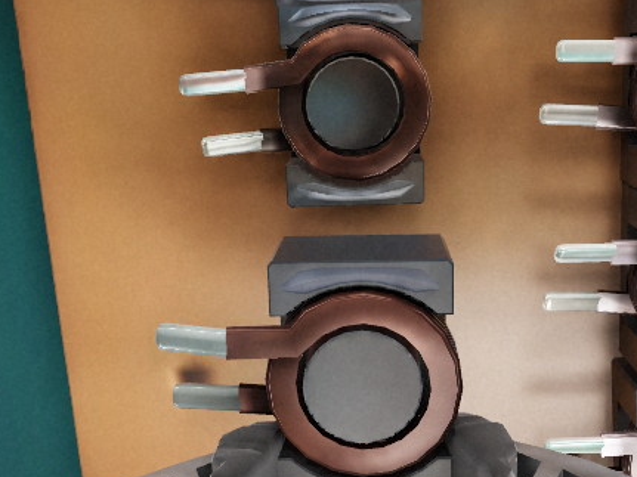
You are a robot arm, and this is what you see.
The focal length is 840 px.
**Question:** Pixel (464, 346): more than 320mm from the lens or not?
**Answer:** No

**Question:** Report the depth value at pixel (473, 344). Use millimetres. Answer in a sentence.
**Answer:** The distance between the camera and pixel (473, 344) comes out to 158mm.

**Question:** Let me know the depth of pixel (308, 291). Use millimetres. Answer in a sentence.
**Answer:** The distance between the lens and pixel (308, 291) is 102mm.

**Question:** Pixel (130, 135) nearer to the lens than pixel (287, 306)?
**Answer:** No

